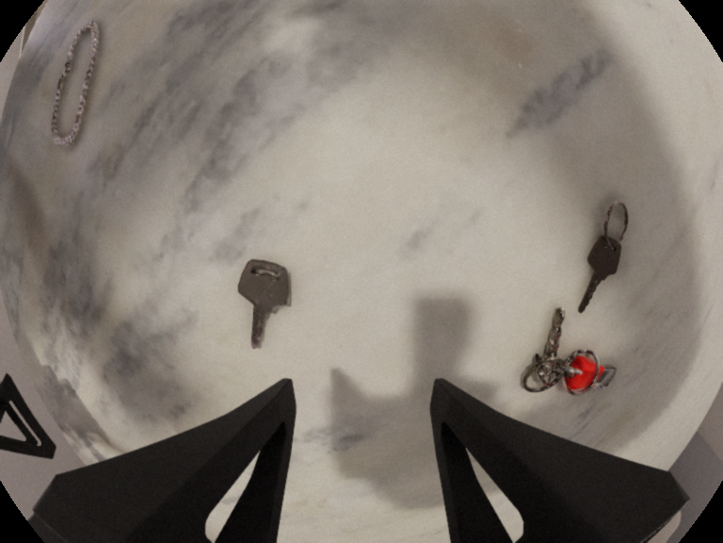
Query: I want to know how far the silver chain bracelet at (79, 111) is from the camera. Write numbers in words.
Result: Nine centimetres
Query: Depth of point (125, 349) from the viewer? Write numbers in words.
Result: Fourteen centimetres
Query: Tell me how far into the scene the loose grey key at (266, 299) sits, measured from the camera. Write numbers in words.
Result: Twelve centimetres
